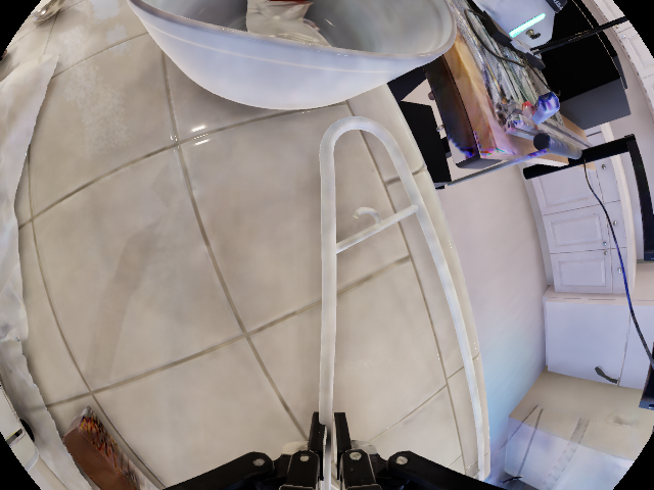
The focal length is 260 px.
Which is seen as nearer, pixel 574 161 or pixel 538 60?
pixel 538 60

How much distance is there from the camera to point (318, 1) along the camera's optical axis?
141 mm

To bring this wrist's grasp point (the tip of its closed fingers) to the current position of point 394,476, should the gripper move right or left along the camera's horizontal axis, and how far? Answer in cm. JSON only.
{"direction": "right", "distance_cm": 2.5}

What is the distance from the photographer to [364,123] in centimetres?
11.8

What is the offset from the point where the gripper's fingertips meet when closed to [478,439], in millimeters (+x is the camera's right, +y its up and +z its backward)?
(140, -78, -40)

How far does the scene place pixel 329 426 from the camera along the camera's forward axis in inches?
4.37

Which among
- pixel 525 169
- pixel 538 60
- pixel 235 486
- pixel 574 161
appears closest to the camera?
pixel 235 486

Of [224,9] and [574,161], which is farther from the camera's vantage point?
[574,161]

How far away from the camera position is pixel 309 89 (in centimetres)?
9.0

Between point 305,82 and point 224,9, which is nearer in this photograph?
point 305,82

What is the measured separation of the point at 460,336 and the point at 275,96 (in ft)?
0.551

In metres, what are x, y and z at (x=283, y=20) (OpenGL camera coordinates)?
(-0.029, 0.148, -0.124)

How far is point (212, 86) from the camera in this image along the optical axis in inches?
3.76

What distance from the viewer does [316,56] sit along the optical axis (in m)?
0.064

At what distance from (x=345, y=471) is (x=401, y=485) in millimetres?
24

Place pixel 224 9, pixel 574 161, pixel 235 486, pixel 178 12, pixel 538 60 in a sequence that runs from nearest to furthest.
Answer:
pixel 235 486 < pixel 178 12 < pixel 224 9 < pixel 538 60 < pixel 574 161

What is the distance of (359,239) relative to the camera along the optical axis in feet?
0.385

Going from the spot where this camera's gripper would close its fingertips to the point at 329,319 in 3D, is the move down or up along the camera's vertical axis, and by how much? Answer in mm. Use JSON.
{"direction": "up", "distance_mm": 71}

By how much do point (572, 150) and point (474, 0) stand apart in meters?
0.313

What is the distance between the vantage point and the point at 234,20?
127 mm

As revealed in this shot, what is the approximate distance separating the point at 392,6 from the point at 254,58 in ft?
0.457

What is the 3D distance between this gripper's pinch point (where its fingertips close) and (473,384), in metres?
0.108

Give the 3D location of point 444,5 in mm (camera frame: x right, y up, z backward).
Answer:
(69, 141, -95)

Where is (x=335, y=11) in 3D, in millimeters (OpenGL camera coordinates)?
(7, 183, -145)

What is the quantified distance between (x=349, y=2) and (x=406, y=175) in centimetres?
15.2

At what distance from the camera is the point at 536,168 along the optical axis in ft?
1.565
